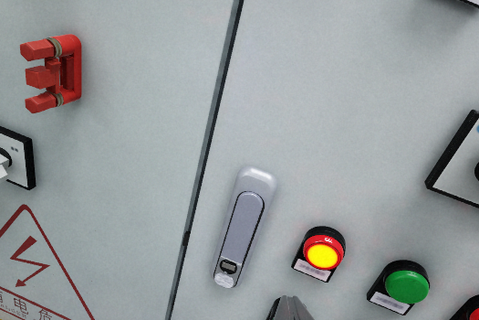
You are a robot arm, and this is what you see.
pixel (467, 122) L/R of the jaws: right
Up/down to aim the gripper at pixel (467, 122) (camera frame): up
tool tip to pixel (467, 122) along axis (mm): 77
